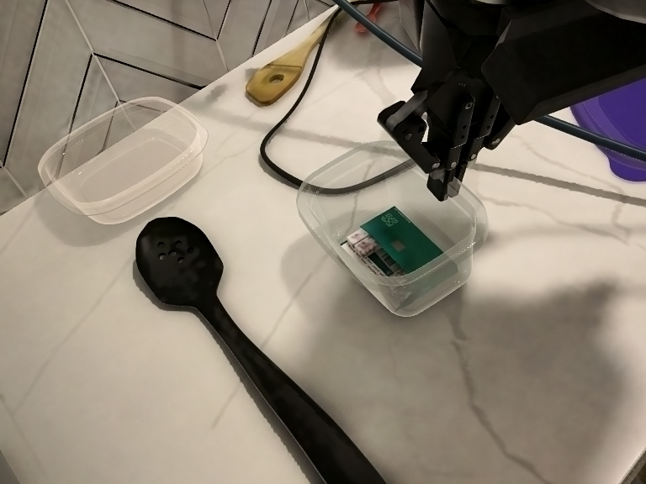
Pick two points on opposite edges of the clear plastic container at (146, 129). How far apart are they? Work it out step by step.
Physical size ≈ 16.7 cm
Opposite edges: (59, 202), (195, 117)
Size in the image = √((195 − 59)² + (202 − 117)²) = 160 px
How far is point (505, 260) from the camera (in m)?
0.494
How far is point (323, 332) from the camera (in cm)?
48.3
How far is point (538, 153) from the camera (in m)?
0.574
